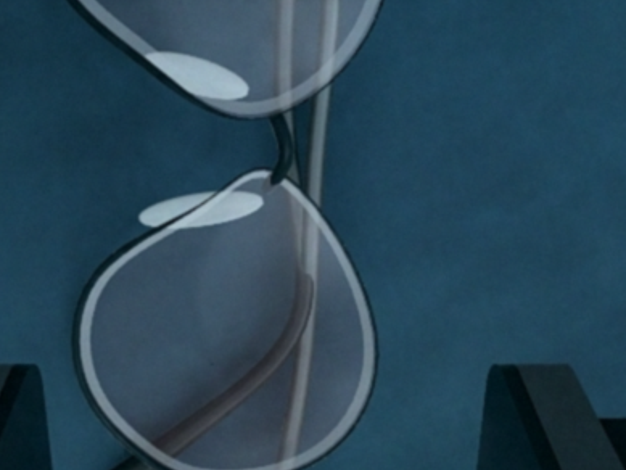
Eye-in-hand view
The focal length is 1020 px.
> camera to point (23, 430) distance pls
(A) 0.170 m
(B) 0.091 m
B
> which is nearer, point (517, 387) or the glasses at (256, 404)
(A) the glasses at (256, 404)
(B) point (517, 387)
B
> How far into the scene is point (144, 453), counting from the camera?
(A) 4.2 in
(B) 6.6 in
B
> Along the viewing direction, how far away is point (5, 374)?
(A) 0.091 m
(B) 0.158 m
A
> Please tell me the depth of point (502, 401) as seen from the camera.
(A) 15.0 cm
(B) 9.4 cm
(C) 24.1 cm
B
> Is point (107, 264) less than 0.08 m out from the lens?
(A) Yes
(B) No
B
